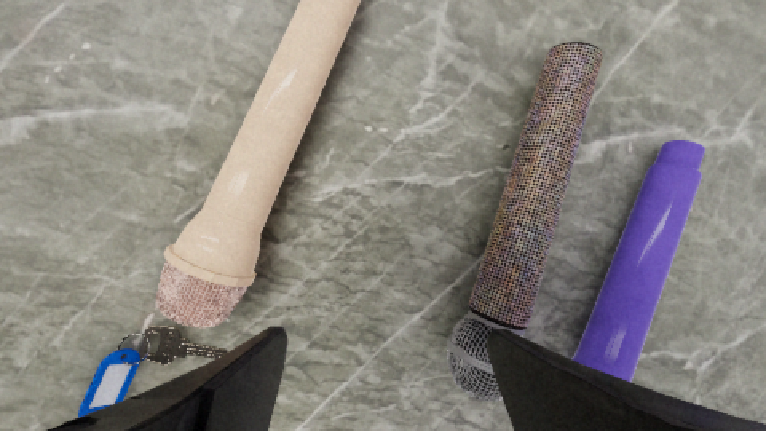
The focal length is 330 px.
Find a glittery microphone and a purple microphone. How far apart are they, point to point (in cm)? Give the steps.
Glittery microphone: pixel (538, 160), depth ≈ 21.2 cm
Purple microphone: pixel (623, 337), depth ≈ 22.8 cm
Difference in the image plane ≈ 13.6 cm
Depth difference = 22.8 − 21.2 = 1.6 cm
Total distance = √(difference in the image plane² + depth difference²) = √(13.6² + 1.6²) = 13.7 cm
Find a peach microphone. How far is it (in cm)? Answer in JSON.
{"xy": [229, 259], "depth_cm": 17.6}
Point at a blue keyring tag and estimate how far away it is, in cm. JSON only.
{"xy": [117, 385], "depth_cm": 20.6}
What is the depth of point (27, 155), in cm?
19.6
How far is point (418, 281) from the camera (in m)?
0.240
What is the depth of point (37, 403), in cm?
20.5
